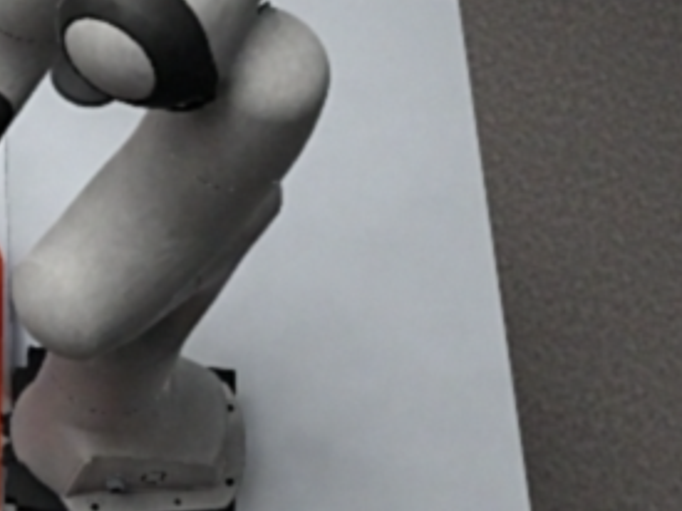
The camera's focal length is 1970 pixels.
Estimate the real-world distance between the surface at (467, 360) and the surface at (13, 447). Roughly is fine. 0.5 m
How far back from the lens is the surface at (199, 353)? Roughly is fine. 2.0 m
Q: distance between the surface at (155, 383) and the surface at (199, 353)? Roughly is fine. 0.3 m
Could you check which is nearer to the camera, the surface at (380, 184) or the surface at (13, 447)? The surface at (13, 447)
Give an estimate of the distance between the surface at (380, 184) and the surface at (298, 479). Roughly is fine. 0.4 m
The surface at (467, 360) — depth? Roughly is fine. 2.0 m
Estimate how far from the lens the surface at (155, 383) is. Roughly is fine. 1.7 m
